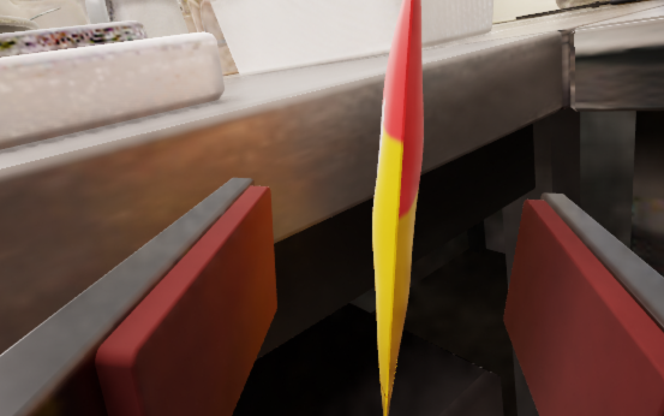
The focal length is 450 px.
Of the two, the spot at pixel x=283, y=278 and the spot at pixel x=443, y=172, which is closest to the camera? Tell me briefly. It's the spot at pixel x=283, y=278.
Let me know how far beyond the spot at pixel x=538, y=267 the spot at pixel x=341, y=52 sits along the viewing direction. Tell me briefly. That's about 27.9 centimetres.
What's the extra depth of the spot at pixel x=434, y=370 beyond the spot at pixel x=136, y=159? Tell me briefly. by 26.9 centimetres
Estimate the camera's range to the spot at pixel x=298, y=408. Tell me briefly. Estimated at 37.9 centimetres.
